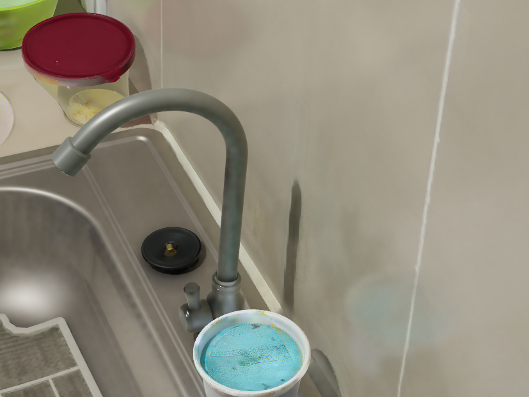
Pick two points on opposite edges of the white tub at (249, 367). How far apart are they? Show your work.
Actual span ~ 9.5 cm
Edge pixels: (204, 385), (310, 347)
Apparent span = sqrt((310 - 204)**2 + (385 - 347)**2) = 113 px
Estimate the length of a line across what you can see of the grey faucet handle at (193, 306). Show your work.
Actual span ~ 2.6 cm
Edge pixels: (179, 312), (207, 302)
Apparent span = sqrt((207 - 179)**2 + (312 - 302)**2) = 30 px
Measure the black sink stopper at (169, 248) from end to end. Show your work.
Actual span ~ 5.7 cm
Edge pixels: (141, 248), (201, 248)
Apparent span = 201 - 141 = 60 px
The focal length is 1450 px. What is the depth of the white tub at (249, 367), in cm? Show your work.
Distance = focal length * actual span / apparent span = 1450 * 9.5 / 113 = 121.9 cm
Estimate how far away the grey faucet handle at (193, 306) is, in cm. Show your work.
Distance = focal length * actual span / apparent span = 1450 * 2.6 / 30 = 125.7 cm
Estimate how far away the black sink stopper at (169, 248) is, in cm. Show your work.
Distance = focal length * actual span / apparent span = 1450 * 5.7 / 60 = 137.8 cm
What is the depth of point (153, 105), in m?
1.100
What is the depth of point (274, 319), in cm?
125.3
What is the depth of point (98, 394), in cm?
141.1
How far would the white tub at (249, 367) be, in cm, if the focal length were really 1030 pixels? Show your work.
Distance = focal length * actual span / apparent span = 1030 * 9.5 / 113 = 86.6 cm
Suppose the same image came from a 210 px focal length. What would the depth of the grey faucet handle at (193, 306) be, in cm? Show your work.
Distance = focal length * actual span / apparent span = 210 * 2.6 / 30 = 18.2 cm
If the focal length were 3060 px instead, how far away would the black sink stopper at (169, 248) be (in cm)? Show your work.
Distance = focal length * actual span / apparent span = 3060 * 5.7 / 60 = 290.7 cm
